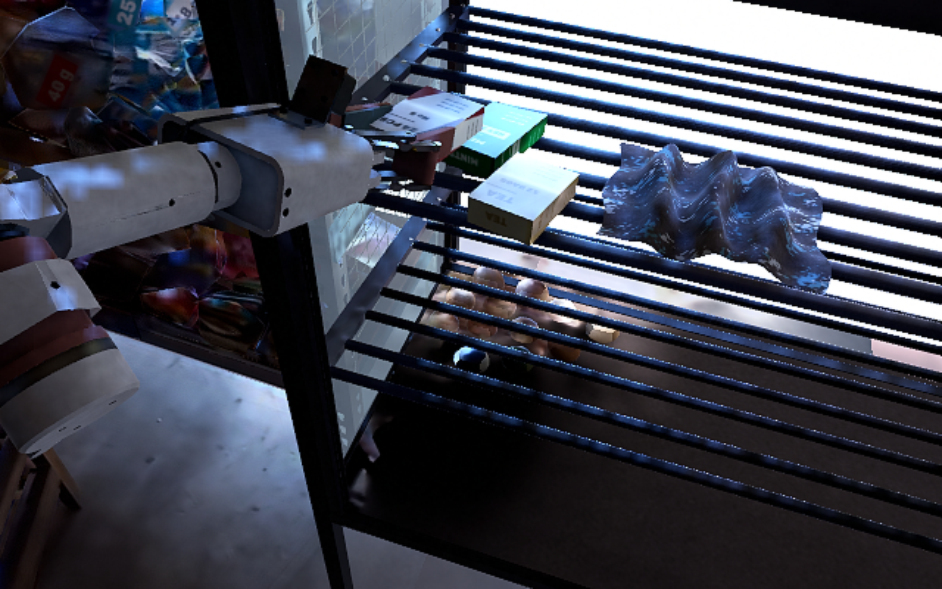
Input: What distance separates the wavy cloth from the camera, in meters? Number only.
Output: 0.586
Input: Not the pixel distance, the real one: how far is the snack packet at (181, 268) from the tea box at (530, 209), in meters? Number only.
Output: 0.819
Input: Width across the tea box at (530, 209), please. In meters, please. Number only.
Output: 0.064
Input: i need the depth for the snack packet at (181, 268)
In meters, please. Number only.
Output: 1.174
